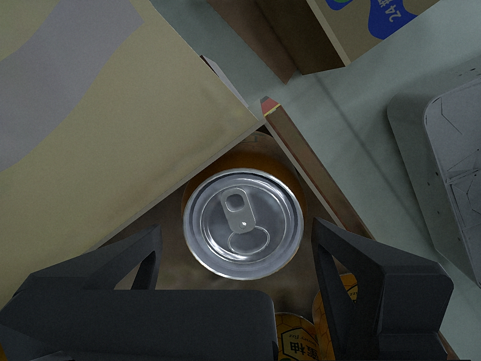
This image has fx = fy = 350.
<question>Q: how far are the fingertips from point (138,226)? [inches] Round it. Say it as you would aloud.</question>
<answer>Five inches</answer>
<question>Left of the end effector or right of it, where's point (164,242)?</question>
<answer>Left</answer>
<question>How far is point (192,266) from the fingertips, broken down into sideways, up-down and forward-back? [inches] Round it. Say it as you would aloud.</question>
<answer>Left: one inch, down: three inches, forward: three inches</answer>
<question>Along the approach direction, how far must the gripper still advance to reach point (164,242)? [inches] Round it. Say it as you would aloud.</question>
<answer>Three inches</answer>
